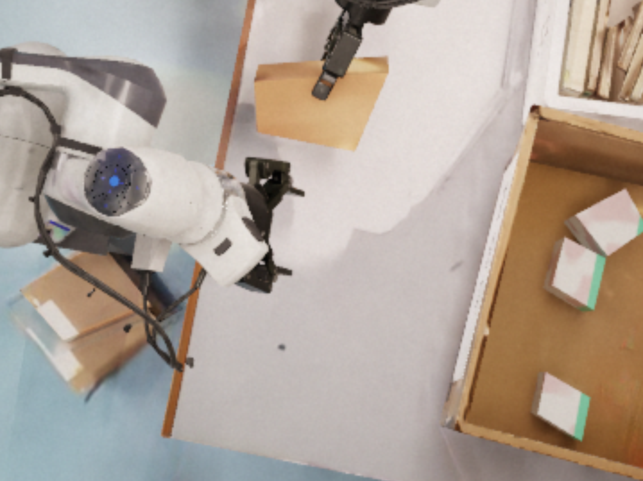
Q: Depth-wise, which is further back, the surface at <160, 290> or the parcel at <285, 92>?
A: The surface at <160, 290>.
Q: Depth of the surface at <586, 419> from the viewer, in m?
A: 2.03 m.
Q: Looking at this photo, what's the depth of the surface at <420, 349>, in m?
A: 2.05 m.
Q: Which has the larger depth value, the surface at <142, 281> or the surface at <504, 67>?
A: The surface at <504, 67>.
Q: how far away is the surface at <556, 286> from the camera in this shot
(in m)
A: 1.96 m.
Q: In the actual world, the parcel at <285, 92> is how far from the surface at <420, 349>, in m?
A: 0.44 m.
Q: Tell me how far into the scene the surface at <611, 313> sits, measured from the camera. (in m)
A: 2.04 m.
